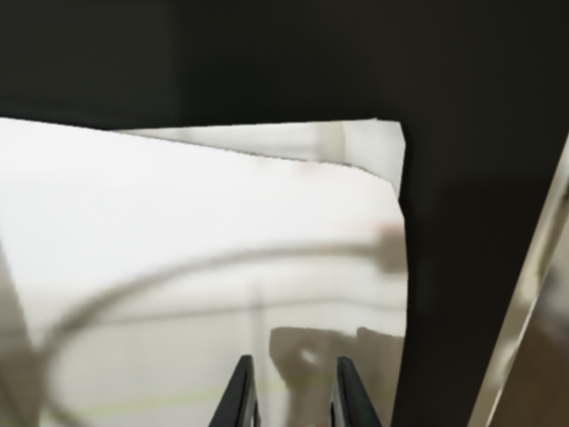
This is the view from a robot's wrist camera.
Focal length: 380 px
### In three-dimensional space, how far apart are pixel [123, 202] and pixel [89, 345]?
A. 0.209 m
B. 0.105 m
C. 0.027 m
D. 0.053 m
D

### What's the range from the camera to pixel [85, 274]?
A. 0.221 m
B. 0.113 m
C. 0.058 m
B

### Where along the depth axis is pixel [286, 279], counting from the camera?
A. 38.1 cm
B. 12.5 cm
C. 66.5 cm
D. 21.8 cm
B

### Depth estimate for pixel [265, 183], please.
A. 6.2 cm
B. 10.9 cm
B

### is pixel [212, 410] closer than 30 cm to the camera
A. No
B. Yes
B

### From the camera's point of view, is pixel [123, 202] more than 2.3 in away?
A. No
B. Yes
B

